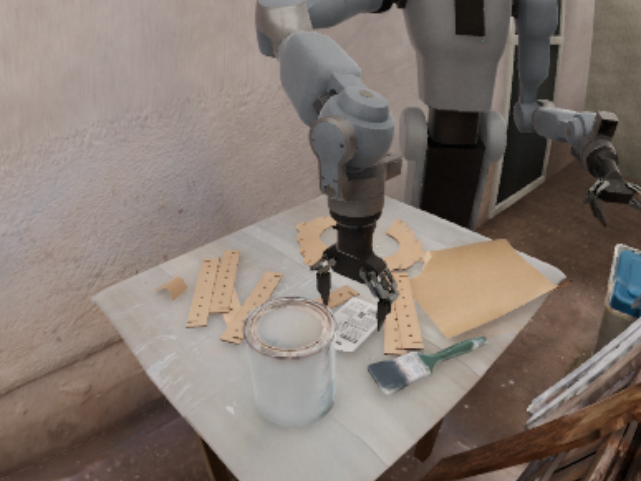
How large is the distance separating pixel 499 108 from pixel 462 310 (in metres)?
1.810

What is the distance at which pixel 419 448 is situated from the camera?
3.936 ft

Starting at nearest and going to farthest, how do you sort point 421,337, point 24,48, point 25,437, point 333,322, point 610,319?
1. point 333,322
2. point 421,337
3. point 24,48
4. point 25,437
5. point 610,319

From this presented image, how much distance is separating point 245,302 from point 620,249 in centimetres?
166.2

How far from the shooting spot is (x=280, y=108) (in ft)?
4.159

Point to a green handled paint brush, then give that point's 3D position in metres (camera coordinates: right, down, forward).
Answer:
[393, 377], at (0.102, 0.185, 0.590)

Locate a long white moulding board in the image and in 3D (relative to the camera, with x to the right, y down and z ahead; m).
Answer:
(608,350), at (0.803, 0.294, 1.042)

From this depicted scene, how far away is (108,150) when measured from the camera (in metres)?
0.965

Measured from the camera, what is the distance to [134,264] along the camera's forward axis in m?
1.130

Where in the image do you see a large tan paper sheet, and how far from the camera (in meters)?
(454, 274), 0.815 meters

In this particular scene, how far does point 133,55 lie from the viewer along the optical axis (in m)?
0.916

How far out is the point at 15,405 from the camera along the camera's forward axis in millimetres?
1002

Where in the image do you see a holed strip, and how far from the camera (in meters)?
(207, 272), 0.825 meters

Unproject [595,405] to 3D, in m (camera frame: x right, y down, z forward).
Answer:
(0.556, 0.319, 0.741)

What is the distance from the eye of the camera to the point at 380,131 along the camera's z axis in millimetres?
494

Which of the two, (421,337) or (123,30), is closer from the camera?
(421,337)

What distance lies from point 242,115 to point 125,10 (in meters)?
0.437

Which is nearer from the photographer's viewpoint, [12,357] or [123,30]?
[123,30]

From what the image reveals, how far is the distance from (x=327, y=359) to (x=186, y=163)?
79.9 centimetres

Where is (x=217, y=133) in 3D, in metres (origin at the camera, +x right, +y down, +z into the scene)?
(-0.272, -0.288, 1.158)

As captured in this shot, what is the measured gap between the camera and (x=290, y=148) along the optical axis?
1.351 metres
